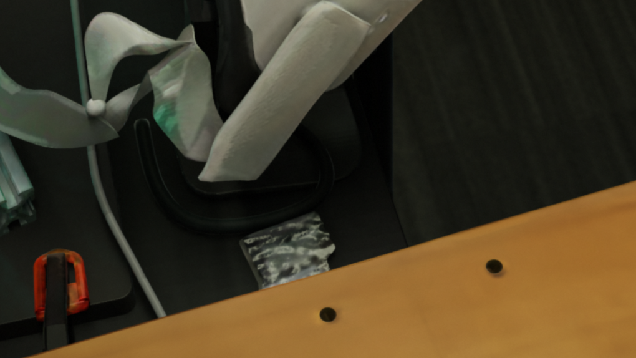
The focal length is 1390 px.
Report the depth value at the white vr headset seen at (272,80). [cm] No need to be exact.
66
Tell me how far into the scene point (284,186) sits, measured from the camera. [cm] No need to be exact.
80
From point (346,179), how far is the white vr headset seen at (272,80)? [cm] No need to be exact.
16
